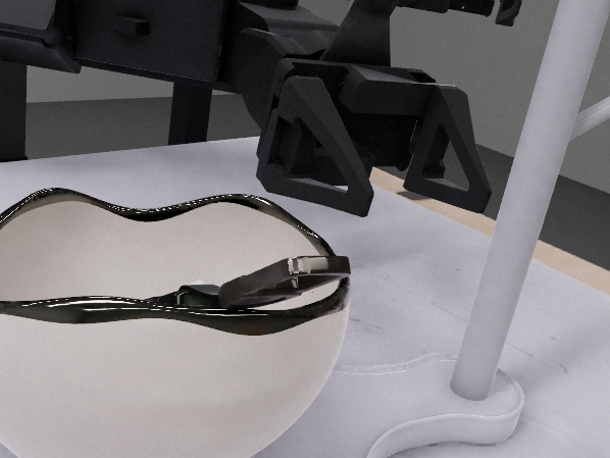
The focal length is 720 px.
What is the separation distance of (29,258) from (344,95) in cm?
19.8

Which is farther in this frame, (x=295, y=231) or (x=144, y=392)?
(x=295, y=231)

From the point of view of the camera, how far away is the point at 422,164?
0.429 m

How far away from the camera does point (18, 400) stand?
0.647ft

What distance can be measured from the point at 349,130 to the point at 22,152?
2.096ft

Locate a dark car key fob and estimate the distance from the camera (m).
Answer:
(293,274), 0.170 m

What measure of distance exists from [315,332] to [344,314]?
21 mm

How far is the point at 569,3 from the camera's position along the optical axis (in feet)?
0.877

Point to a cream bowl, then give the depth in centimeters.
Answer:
(213, 401), 20.3 centimeters

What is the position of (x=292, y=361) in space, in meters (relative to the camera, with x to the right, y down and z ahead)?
(-0.004, 0.039, 0.216)

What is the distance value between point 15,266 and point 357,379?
0.155 m

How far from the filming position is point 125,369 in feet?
0.627

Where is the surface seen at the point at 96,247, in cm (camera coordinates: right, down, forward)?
(-8.8, 0.8, 30.7)

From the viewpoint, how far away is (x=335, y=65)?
0.407 metres

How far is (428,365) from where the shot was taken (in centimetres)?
35.4

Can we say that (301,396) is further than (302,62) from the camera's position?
No

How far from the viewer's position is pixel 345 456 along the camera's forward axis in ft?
0.929

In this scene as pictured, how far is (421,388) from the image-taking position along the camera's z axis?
33.5 cm

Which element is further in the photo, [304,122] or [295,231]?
[304,122]
